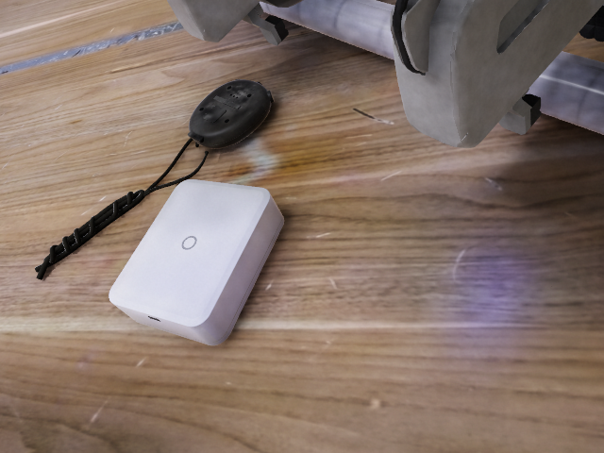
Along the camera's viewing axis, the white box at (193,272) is 0.291 m out.
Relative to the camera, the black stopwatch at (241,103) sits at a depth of 0.391 m.
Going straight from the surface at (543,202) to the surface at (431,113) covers 0.101 m.
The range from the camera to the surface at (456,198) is 0.297 m.
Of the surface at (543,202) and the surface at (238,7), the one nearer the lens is the surface at (543,202).
